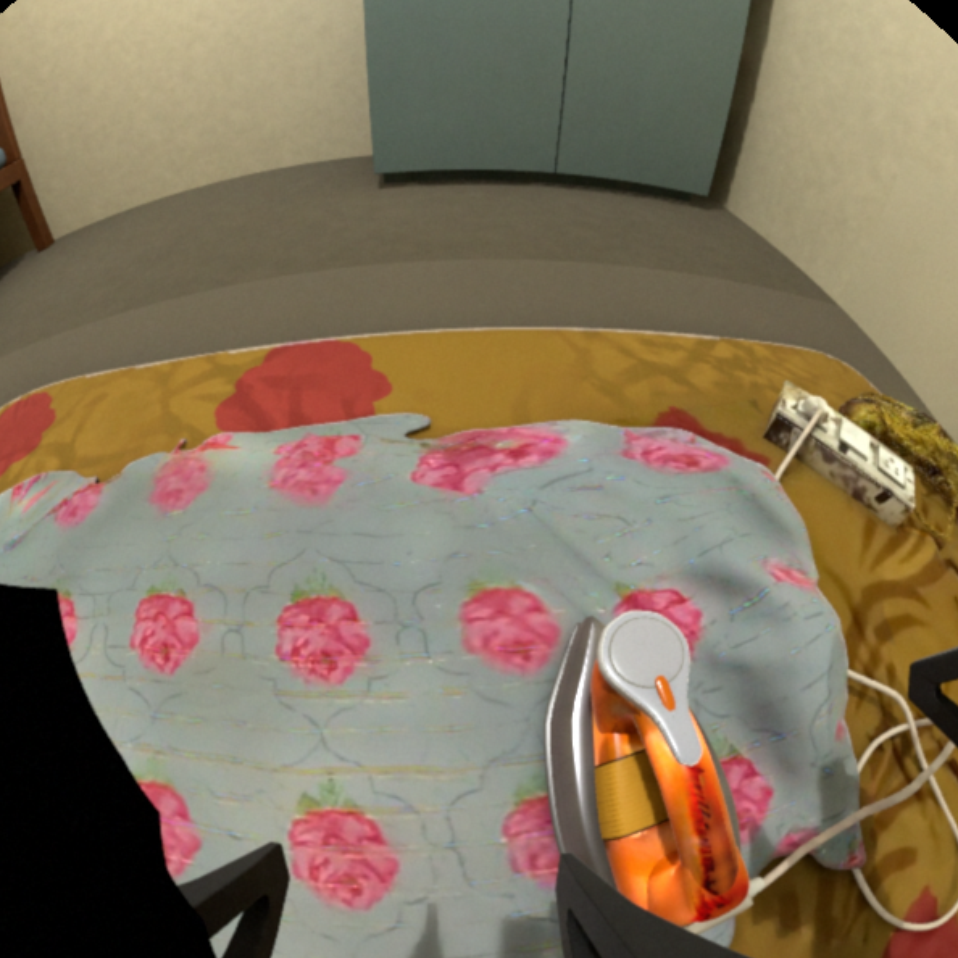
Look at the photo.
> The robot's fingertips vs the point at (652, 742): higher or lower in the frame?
Lower.
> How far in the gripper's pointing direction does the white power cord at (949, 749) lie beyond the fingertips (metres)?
Approximately 0.061 m.
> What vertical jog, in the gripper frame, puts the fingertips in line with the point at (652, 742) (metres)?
0.031 m down.
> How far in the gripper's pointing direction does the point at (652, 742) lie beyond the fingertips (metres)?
Approximately 0.115 m.
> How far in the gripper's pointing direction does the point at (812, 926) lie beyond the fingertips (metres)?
Approximately 0.097 m.
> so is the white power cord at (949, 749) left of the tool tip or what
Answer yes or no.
No.
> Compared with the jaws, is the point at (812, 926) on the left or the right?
Right.
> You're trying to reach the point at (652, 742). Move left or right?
Right.
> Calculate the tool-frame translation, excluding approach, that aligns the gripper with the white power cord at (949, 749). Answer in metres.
0.309 m right, 0.052 m down.
